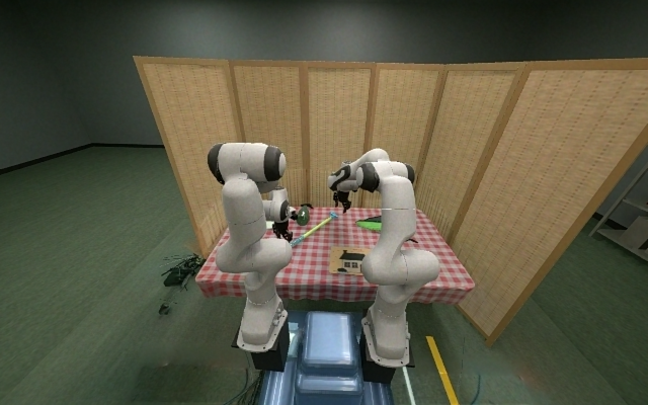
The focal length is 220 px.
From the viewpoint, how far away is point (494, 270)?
1.399 metres

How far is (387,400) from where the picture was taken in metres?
0.963

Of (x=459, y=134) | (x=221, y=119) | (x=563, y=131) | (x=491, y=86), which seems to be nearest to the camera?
(x=563, y=131)

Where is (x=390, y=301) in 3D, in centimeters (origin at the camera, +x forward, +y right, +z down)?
(74.8, 22.7, 33.8)

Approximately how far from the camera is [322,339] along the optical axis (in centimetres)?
81.9

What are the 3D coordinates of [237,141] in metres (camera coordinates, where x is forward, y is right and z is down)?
(1.762, -0.699, -0.495)

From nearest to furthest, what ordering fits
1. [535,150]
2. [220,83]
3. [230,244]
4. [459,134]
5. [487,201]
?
[230,244], [535,150], [487,201], [459,134], [220,83]

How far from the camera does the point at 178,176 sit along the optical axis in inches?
68.77

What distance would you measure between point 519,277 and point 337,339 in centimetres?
117.8

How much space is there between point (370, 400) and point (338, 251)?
0.675 meters

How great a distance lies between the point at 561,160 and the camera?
3.324ft

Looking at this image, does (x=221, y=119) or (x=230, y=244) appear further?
(x=221, y=119)

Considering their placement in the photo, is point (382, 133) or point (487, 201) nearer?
point (487, 201)

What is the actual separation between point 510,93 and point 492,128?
0.183 meters

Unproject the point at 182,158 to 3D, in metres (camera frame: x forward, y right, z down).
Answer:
(1.696, -1.098, -0.342)

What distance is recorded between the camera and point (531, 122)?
1083 mm

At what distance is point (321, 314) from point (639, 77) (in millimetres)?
1471

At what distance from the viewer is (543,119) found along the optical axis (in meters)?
1.041

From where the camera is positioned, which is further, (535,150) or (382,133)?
(382,133)

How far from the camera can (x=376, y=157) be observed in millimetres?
843

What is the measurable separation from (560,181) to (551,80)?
1.524 feet

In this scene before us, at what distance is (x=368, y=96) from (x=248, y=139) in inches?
38.01

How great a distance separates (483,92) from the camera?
1265 mm
